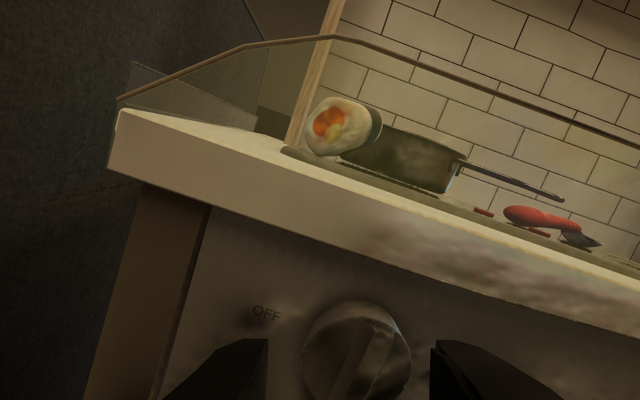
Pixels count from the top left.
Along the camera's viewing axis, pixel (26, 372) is twelve inches out.
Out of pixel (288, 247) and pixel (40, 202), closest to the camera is pixel (288, 247).
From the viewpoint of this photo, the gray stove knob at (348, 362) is four inches away.
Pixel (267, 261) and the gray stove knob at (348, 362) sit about two inches from each other.
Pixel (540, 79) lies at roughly fourteen inches from the camera.
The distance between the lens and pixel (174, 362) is five inches.
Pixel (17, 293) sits ten inches from the camera.
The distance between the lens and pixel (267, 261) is five inches.
